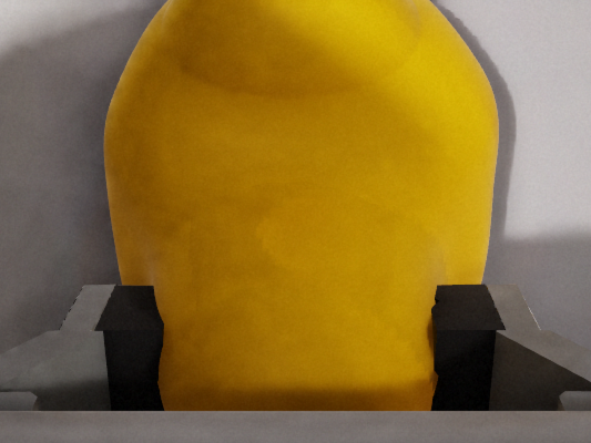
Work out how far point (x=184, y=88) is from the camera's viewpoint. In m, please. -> 0.123 metres
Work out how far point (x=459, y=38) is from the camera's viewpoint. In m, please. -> 0.136 metres
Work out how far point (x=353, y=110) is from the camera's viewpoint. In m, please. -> 0.122 metres
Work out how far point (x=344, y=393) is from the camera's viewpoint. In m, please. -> 0.108 metres
